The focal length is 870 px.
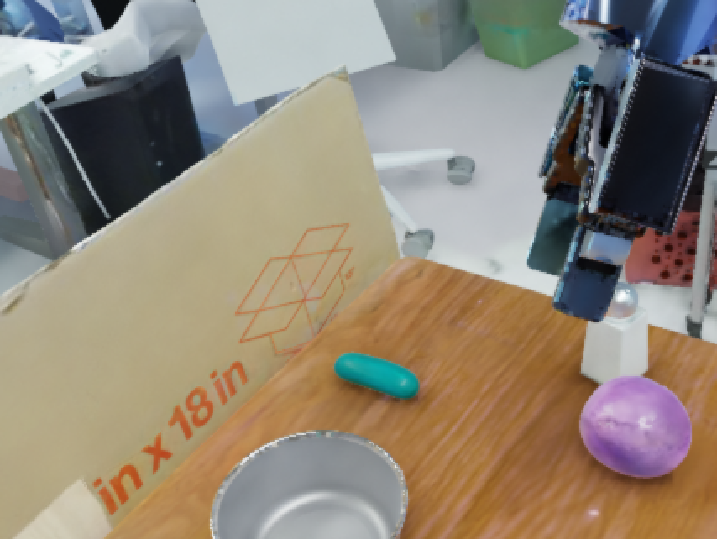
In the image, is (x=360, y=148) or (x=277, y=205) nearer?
(x=277, y=205)

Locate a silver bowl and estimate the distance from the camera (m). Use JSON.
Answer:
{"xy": [318, 506], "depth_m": 0.570}

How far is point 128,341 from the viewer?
0.609 metres

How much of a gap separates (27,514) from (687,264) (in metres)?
1.597

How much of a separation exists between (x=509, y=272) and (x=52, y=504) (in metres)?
1.567

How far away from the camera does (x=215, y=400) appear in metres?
0.679

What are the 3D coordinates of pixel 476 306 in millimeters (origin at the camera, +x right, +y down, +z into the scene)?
(98, 31, 723)

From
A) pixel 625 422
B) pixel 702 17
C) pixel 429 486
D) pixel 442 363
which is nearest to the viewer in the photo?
pixel 702 17

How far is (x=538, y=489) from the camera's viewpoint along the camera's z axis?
22.06 inches

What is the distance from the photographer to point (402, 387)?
2.074 feet

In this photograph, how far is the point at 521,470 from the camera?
22.62 inches

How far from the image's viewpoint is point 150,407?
0.628 m

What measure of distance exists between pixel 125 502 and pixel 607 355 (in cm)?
35.9

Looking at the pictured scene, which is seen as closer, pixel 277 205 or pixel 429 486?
pixel 429 486

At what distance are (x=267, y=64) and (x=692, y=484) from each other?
4.658 ft

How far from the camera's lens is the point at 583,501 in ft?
1.798

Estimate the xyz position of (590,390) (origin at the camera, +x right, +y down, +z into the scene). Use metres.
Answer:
(0.167, 0.087, 0.627)

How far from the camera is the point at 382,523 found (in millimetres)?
550

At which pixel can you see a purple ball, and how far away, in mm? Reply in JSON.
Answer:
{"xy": [652, 418], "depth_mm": 525}
